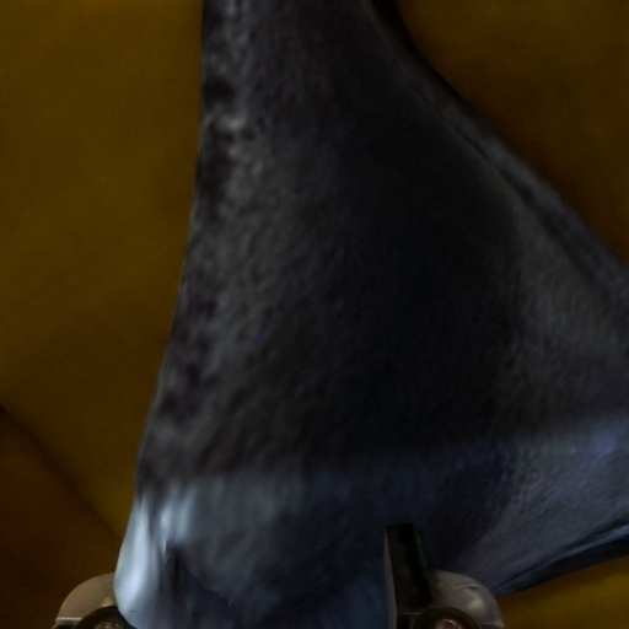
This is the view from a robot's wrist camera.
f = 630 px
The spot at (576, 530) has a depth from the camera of 156 mm.
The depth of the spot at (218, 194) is 113 mm.
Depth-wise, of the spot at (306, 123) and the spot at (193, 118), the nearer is the spot at (306, 123).
